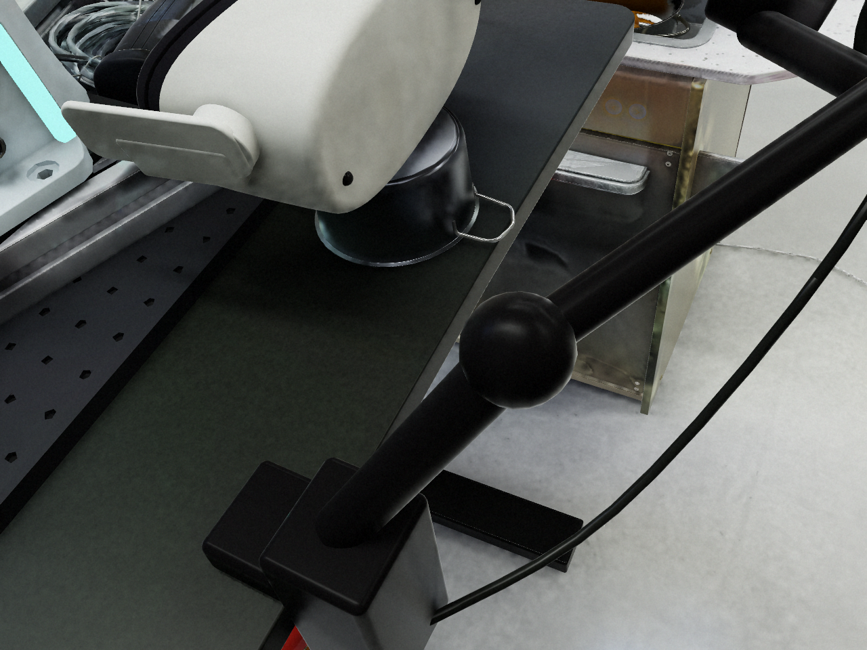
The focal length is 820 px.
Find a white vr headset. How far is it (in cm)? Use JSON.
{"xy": [307, 91], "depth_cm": 31.4}
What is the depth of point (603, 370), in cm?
118.4
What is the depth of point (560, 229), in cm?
101.8
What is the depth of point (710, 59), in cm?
78.1
